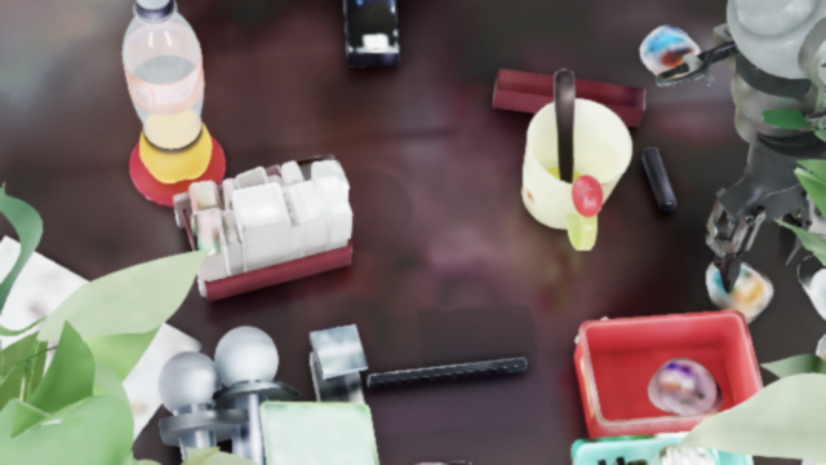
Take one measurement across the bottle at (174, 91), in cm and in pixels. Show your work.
Actual size ≈ 6.1 cm
Edges: (131, 97), (203, 88)
Size in pixels = √((203 − 131)² + (97 − 88)²) = 73 px
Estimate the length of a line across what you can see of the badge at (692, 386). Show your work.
Actual size ≈ 6.5 cm
Edges: (647, 386), (719, 386)
Size in pixels = 719 − 647 = 72 px
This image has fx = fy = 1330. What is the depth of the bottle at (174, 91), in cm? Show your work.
Distance = focal length × actual size / size in pixels = 1330 × 6.1 / 73 = 111.1 cm
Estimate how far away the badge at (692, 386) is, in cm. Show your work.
Distance = focal length × actual size / size in pixels = 1330 × 6.5 / 72 = 120.1 cm
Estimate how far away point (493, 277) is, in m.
1.22
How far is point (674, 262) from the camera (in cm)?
124.3
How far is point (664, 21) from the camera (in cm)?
138.2
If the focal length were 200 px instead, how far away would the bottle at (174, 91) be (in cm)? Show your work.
Distance = focal length × actual size / size in pixels = 200 × 6.1 / 73 = 16.7 cm
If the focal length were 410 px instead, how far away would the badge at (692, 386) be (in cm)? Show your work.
Distance = focal length × actual size / size in pixels = 410 × 6.5 / 72 = 37.0 cm
